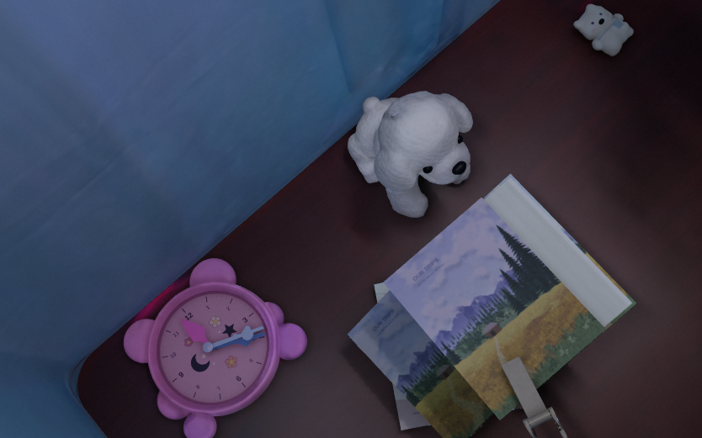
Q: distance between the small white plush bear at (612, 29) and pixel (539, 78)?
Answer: 11.4 centimeters
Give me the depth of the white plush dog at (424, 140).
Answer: 89.2 centimeters
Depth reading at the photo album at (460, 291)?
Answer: 85.7 centimeters
